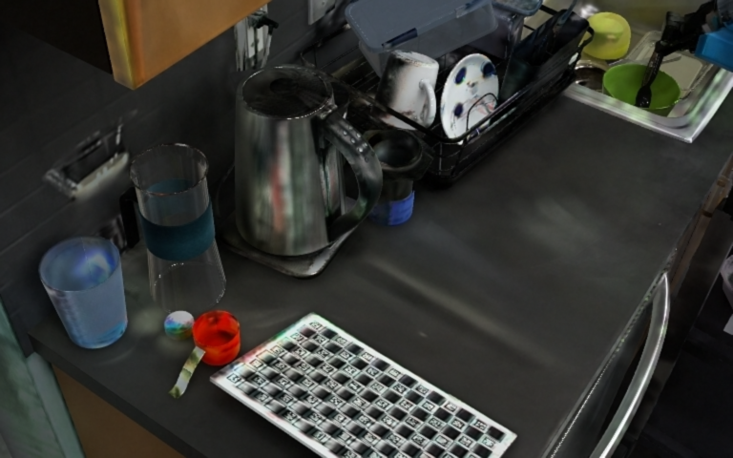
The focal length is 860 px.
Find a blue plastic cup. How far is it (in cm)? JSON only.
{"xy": [100, 316], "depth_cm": 102.0}
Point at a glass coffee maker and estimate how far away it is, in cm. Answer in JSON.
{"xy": [186, 230], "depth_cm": 100.7}
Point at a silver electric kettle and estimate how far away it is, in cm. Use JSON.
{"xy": [304, 167], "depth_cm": 106.6}
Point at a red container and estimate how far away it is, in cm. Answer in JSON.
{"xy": [222, 349], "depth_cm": 102.6}
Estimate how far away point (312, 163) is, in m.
1.069
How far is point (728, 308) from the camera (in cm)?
164.8
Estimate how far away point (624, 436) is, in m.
1.849
